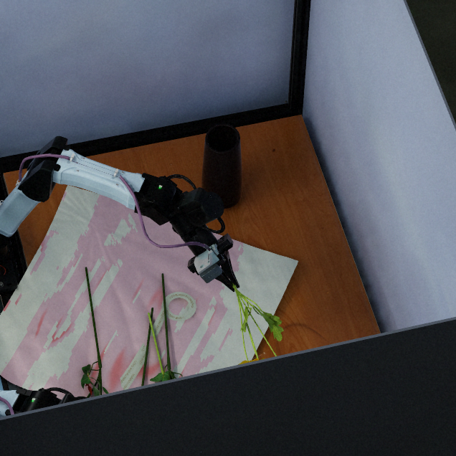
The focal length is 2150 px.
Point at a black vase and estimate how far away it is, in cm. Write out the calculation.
Position in the image: (223, 171)
Edges: (202, 166), (241, 166)
Apparent span = 241 - 202 = 39 px
Physical span: about 8.8 cm
Depth = focal length * physical span / apparent span = 2150 * 8.8 / 39 = 485.1 cm
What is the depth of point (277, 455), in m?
3.842
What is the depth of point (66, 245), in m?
4.763
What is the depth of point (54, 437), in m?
3.555
